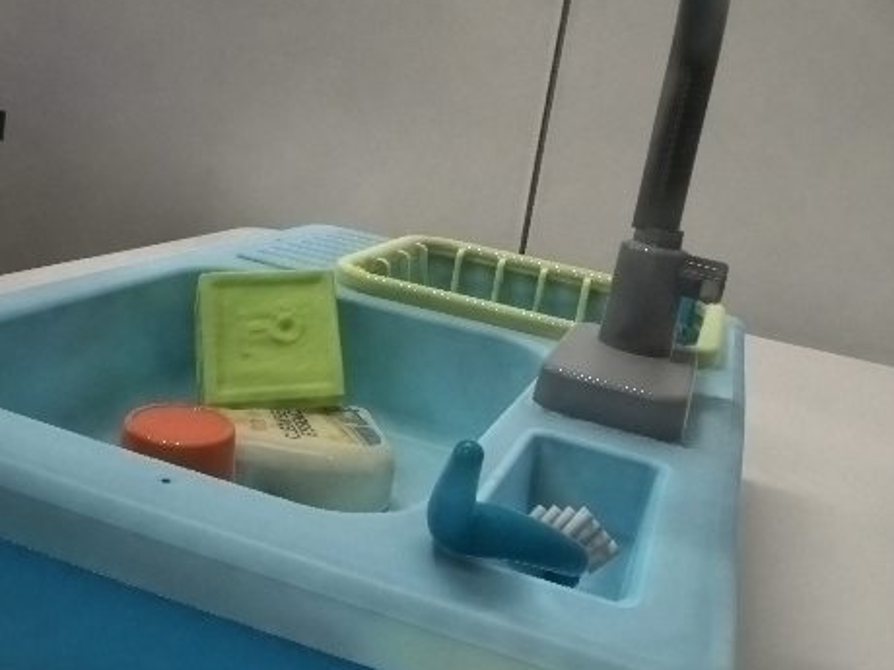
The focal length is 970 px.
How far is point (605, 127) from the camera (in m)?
0.981
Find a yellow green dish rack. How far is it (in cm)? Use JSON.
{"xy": [401, 288], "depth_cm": 43.8}
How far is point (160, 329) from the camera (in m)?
0.427
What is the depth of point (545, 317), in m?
0.420
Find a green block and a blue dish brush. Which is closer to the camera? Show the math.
Green block: at (255, 350), depth ≈ 37.7 cm
Blue dish brush: at (560, 556), depth ≈ 22.7 cm
Depths: 22.7 < 37.7
Closer: blue dish brush
